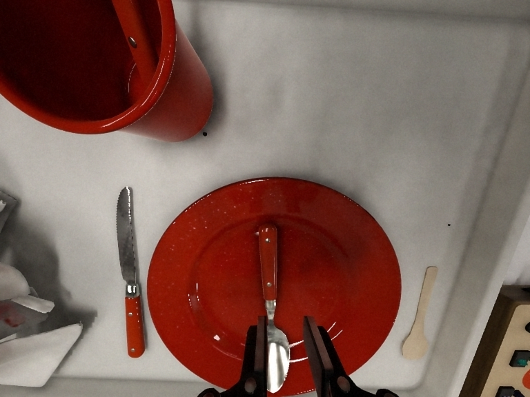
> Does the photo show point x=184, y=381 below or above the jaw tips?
below
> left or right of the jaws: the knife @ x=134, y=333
left
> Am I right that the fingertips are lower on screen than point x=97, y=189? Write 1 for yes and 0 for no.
1
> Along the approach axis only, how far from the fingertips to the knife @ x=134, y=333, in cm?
~6.1 centimetres
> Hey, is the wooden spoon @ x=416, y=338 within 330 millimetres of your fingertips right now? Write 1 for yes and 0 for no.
1
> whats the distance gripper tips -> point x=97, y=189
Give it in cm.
~21.7 centimetres
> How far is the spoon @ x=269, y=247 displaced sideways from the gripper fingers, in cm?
1.0 centimetres to the left
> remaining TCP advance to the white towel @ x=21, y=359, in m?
~0.040 metres
